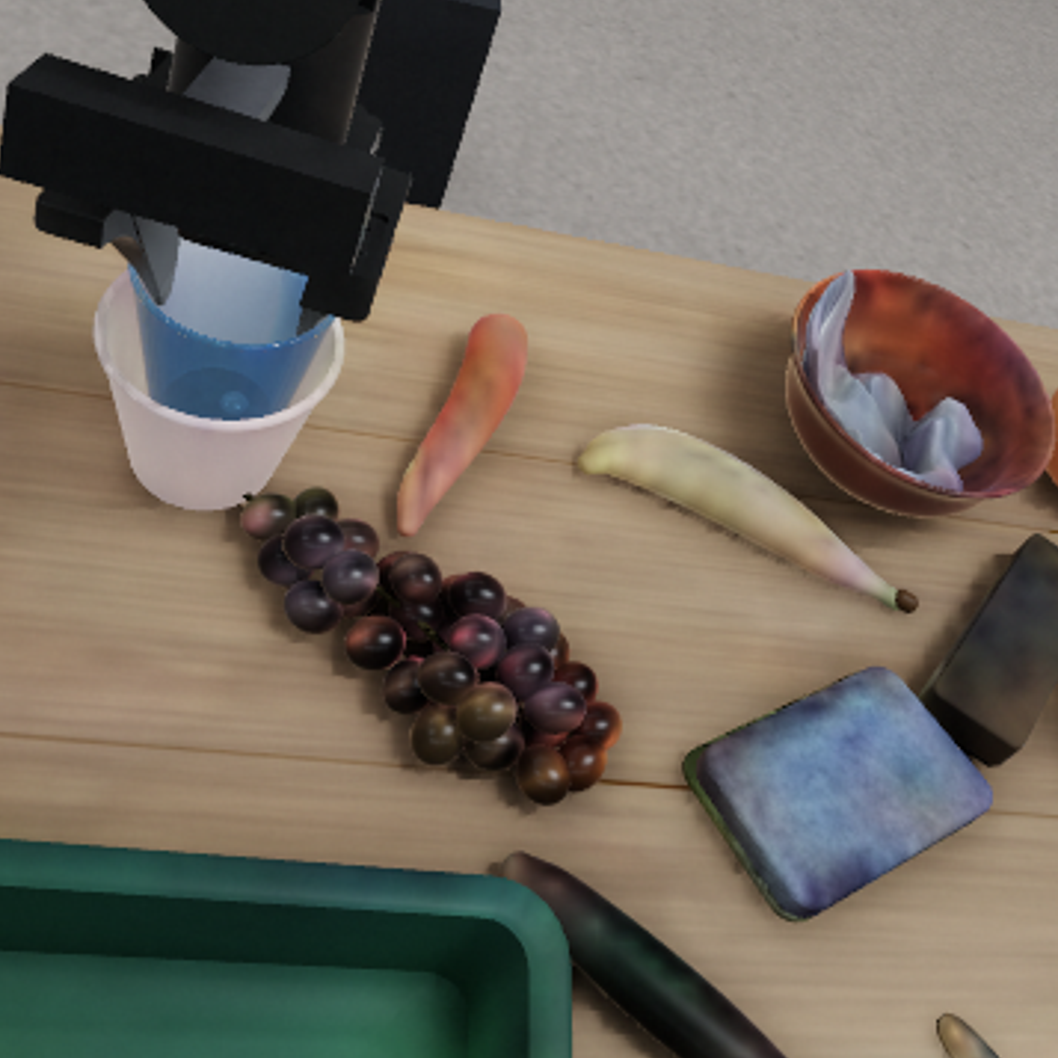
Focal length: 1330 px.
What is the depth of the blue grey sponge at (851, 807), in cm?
52.2
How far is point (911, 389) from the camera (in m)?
0.734
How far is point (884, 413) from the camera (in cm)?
70.0
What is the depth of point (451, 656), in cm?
50.8
